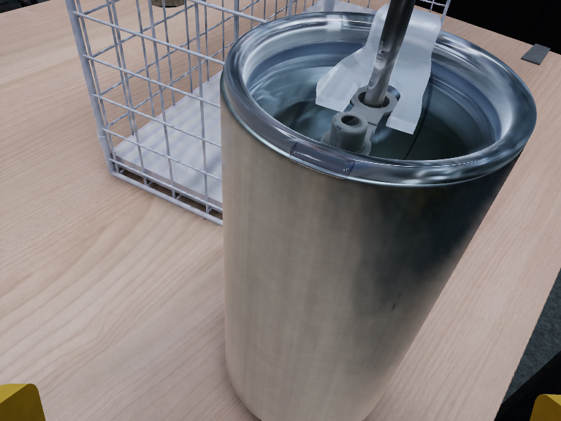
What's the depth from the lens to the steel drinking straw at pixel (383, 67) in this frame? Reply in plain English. It's roughly 0.122 meters from the lens.
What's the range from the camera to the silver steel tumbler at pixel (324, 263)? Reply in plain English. Depth: 0.119 meters.
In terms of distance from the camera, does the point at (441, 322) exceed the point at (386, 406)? Yes.
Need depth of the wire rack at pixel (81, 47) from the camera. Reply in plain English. 0.258 meters from the camera.
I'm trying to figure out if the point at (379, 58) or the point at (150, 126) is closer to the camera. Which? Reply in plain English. The point at (379, 58) is nearer.
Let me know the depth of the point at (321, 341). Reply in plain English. 0.146 meters or so.
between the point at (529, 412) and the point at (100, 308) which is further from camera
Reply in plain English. The point at (529, 412).
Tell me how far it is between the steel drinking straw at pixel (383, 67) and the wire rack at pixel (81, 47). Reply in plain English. I get 0.206 meters.
